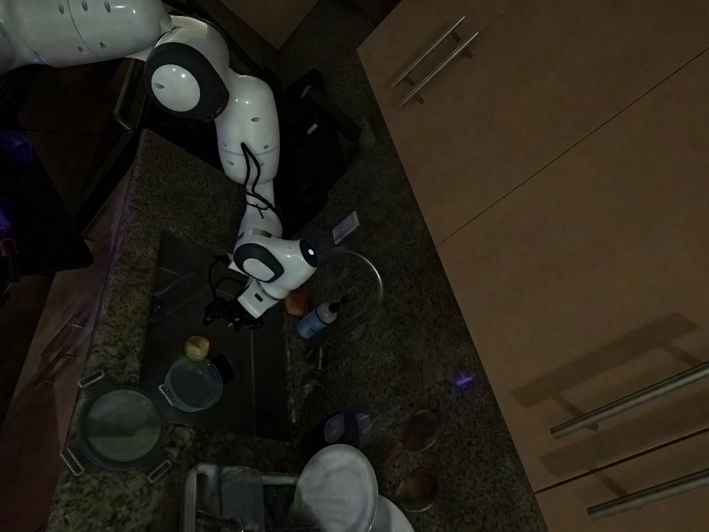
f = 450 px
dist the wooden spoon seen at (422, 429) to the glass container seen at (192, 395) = 58.9 centimetres
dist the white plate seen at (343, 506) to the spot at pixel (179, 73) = 80.5 centimetres
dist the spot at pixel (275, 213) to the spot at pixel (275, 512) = 61.8 centimetres
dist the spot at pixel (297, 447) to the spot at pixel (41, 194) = 88.0 centimetres
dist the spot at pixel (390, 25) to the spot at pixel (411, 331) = 80.5 centimetres
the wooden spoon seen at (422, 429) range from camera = 91.7 centimetres
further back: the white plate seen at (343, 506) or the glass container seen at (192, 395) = the glass container
